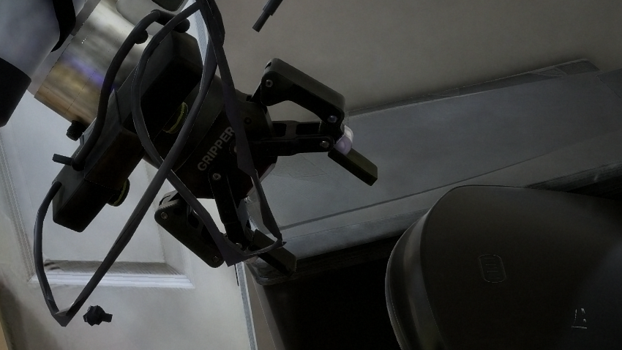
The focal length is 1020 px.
<question>Judging by depth only, is the spot at pixel [415, 123] nearer to the viewer than the spot at pixel [476, 260]?</question>
<answer>no</answer>
<question>Work out how far the spot at pixel [478, 56] is from the camera's viewpoint. In cm, please. Number only.</question>
<answer>113.1</answer>
<question>Along the viewing direction, how far away is the spot at pixel [105, 259]? In cm, please. Number only.</question>
<answer>52.3</answer>
<question>What is the Euclidean distance between the spot at pixel [592, 83] and the spot at pixel [415, 123]? In cm, please. Number only.</question>
<answer>19.1</answer>
<question>What distance separates the spot at pixel [460, 119] from the camera? In cm, please. Number only.</question>
<answer>105.8</answer>
<question>Estimate the distance that separates the spot at pixel [460, 119] and the spot at pixel [105, 259]. In cm, please. Number only.</question>
<answer>60.4</answer>
<question>How far back from the lens is the spot at pixel [478, 275]? In cm, please. Number only.</question>
<answer>71.7</answer>
